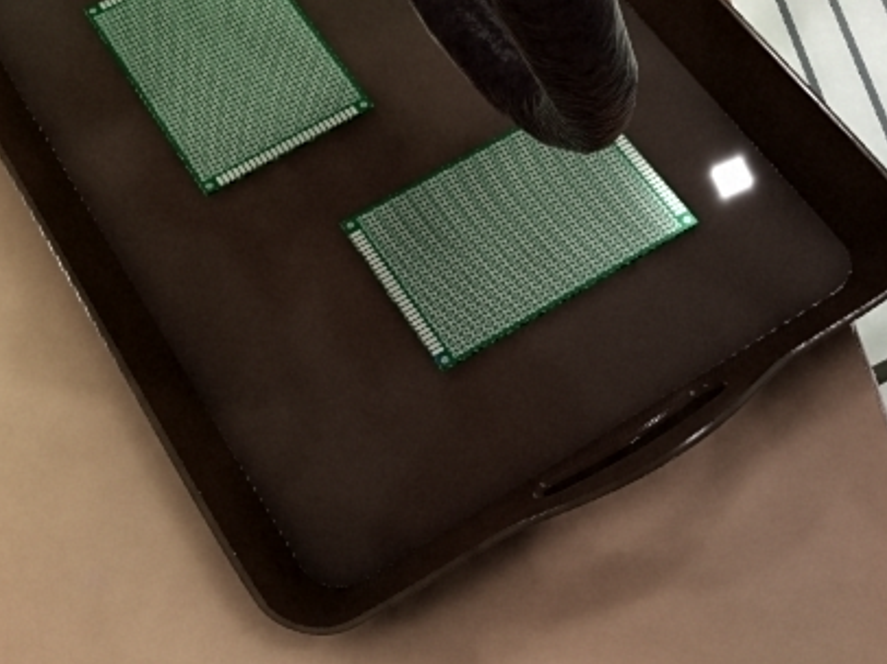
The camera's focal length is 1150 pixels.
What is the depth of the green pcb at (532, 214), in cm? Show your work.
True size ≈ 12.0 cm
Endpoints: (391, 297), (639, 153)
Apparent size = √((639 − 391)² + (297 − 153)²) = 287 px
Distance = focal length × true size / apparent size = 1150 × 12.0 / 287 = 48.1 cm
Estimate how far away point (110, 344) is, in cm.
41.8
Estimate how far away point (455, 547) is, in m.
0.397
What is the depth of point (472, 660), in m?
0.400
